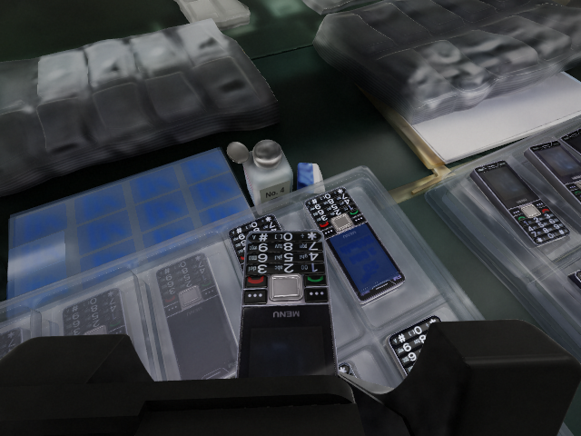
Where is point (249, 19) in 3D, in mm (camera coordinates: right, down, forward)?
(-96, -462, 642)

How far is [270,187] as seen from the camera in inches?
13.24

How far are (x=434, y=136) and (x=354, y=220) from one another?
0.880ft

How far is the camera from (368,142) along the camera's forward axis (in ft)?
1.530

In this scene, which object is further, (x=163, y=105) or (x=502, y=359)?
(x=163, y=105)

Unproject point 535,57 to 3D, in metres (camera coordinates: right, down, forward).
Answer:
(0.404, -0.264, 0.455)

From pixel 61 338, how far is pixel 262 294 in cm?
11.2

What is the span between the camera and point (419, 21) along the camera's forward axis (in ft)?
1.766

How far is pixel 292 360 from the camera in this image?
0.138 metres

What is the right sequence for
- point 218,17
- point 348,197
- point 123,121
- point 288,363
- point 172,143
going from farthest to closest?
point 218,17
point 172,143
point 123,121
point 348,197
point 288,363

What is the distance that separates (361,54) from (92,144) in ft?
1.502

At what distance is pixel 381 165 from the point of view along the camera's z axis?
441 millimetres

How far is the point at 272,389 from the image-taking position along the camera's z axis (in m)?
0.039

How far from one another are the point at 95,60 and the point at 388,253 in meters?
0.604

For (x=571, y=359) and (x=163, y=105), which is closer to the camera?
(x=571, y=359)

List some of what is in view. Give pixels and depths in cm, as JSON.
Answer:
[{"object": "white rectangular slab", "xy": [482, 135], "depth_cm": 44.5}]

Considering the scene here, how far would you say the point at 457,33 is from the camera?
518mm

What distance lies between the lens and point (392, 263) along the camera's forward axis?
0.259 m
